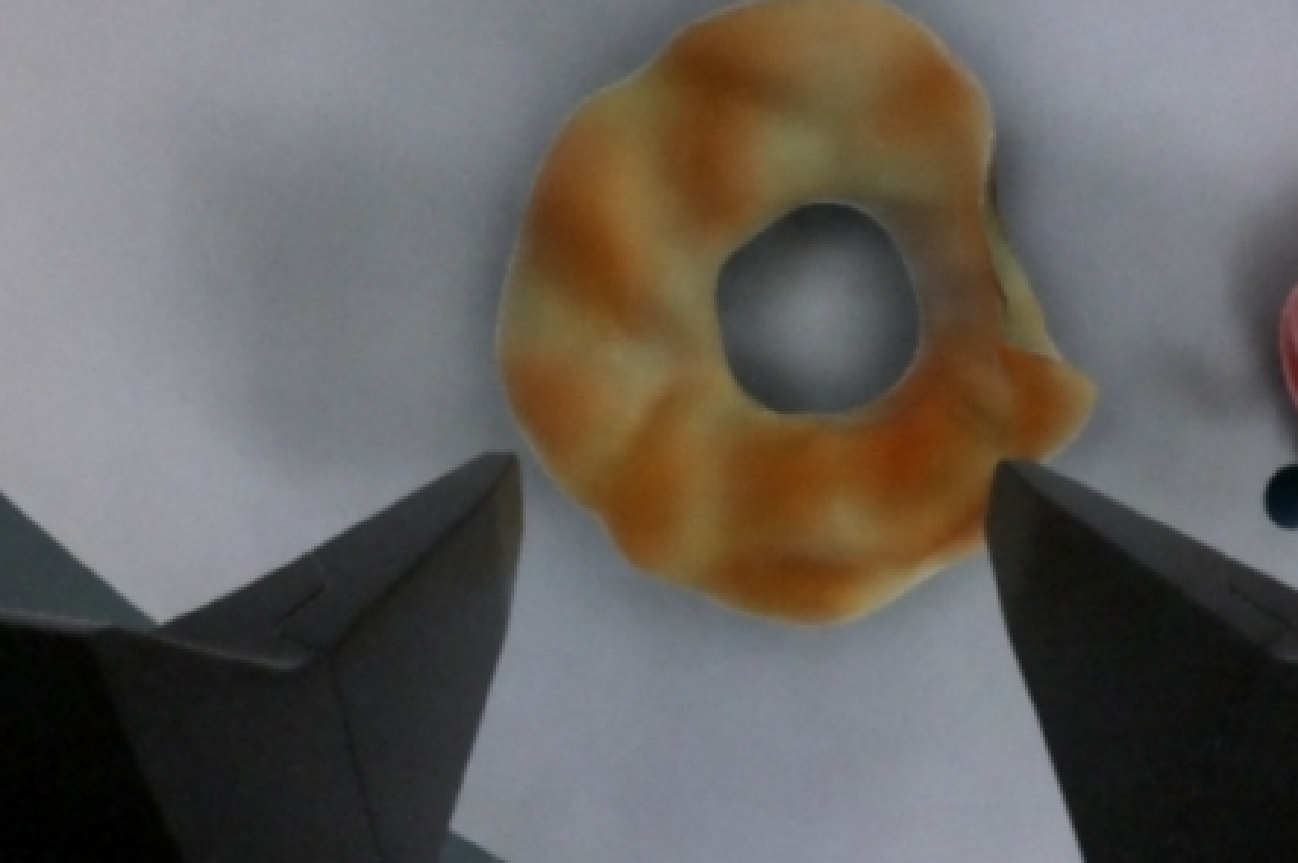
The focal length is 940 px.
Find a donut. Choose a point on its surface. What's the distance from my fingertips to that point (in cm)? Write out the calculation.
Where the fingertips would meet: at (759, 499), depth ~ 11.1 cm
Donut: at (800, 118), depth ~ 13.4 cm
Forward = object depth - fingertip depth = 13.4 - 11.1 = 2.3 cm
Right of the fingertips ~ 1.0 cm
Down from the fingertips ~ -5.4 cm
Distance = sqrt(forward**2 + right**2 + down**2) = sqrt(2.3**2 + 1.0**2 + (-5.4)**2) = 6.0 cm
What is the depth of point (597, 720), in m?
0.19
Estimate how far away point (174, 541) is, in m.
0.19
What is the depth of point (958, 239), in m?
0.14
